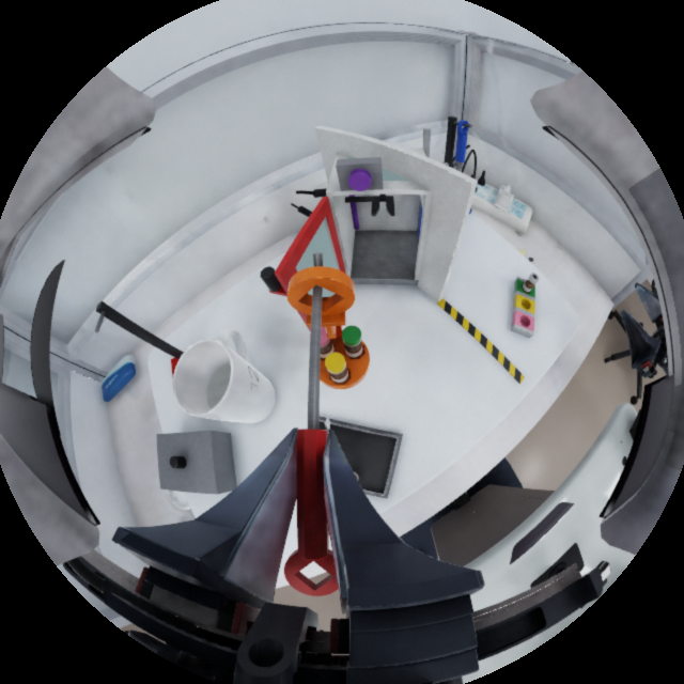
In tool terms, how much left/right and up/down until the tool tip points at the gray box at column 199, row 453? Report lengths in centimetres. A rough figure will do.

left 17 and down 16

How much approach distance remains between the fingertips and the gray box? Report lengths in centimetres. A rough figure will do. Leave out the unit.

10

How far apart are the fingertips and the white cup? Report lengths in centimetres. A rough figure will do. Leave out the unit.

22

